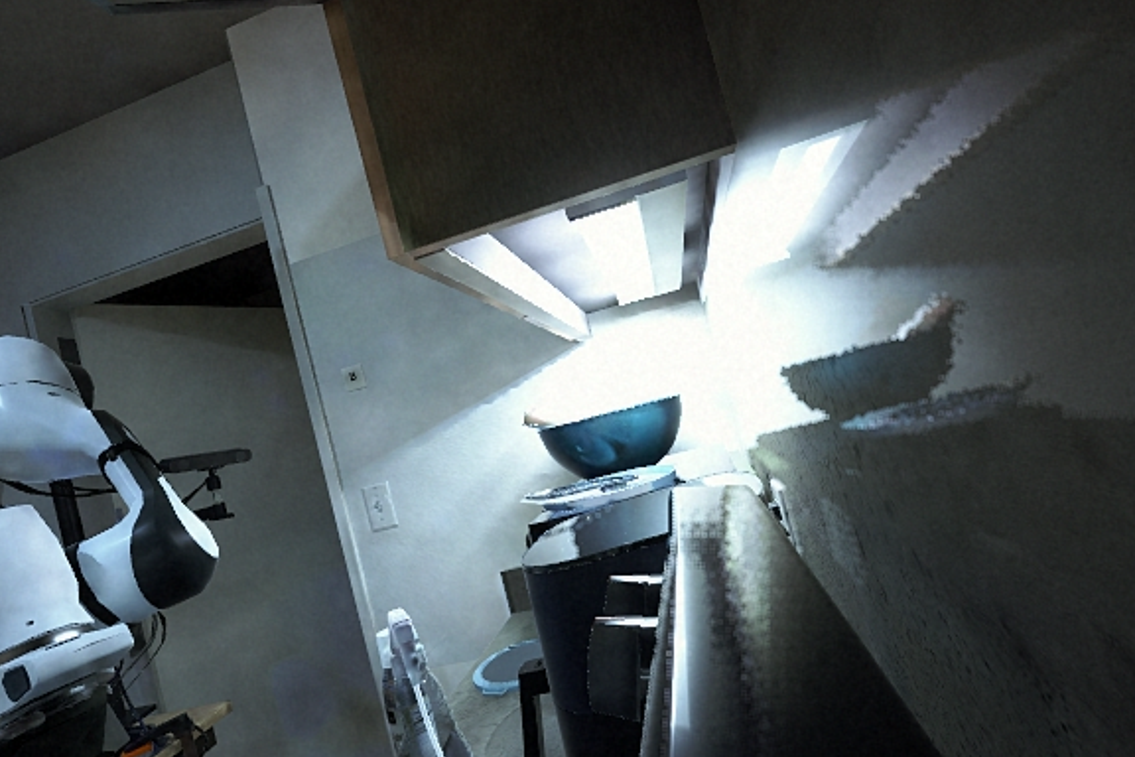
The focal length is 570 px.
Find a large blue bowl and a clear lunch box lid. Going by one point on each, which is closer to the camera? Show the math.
Large blue bowl: pixel (584, 446), depth ≈ 101.4 cm
Clear lunch box lid: pixel (605, 487), depth ≈ 83.5 cm
Depths: 83.5 < 101.4
Closer: clear lunch box lid
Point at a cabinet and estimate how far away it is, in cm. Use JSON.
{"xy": [393, 245], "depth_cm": 49.0}
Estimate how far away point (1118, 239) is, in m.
0.11
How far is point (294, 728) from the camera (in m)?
2.09
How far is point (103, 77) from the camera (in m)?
1.55
